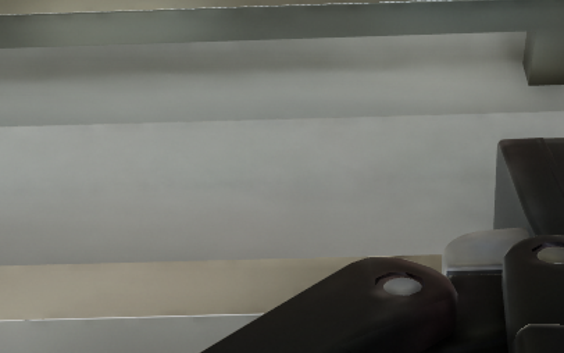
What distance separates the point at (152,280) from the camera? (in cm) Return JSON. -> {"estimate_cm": 17.5}
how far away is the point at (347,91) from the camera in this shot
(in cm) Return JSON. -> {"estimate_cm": 34.5}
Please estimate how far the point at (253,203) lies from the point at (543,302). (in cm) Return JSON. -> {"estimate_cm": 12.3}
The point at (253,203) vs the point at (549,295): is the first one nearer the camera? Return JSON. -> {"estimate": false}
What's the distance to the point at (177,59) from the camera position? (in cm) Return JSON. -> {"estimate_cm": 36.1}
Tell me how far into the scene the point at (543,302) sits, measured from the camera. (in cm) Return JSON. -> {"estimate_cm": 11.5}
